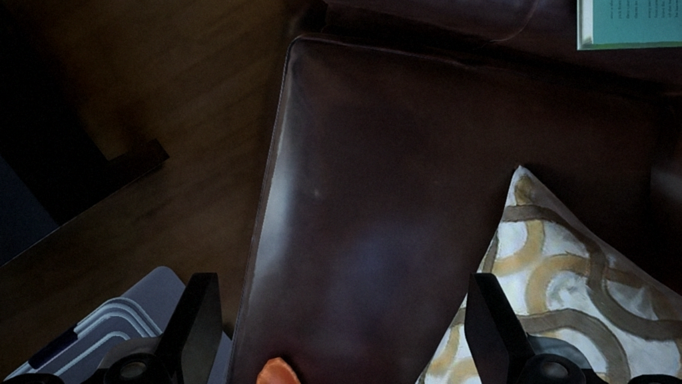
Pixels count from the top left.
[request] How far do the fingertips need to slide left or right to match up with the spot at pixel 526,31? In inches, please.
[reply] 7.0 in right, roughly.
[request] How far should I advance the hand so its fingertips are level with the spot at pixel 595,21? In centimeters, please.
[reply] 31.7 cm more.
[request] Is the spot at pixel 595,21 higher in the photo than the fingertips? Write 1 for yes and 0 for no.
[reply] 1.
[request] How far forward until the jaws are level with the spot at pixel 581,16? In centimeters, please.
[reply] I'd say 34.3 cm.
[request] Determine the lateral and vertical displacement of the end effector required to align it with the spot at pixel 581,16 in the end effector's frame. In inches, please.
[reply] Move 8.1 in right and 2.0 in up.
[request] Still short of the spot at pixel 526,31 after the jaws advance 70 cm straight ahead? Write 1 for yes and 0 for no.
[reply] 0
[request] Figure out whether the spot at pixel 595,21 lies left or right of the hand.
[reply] The spot at pixel 595,21? right.
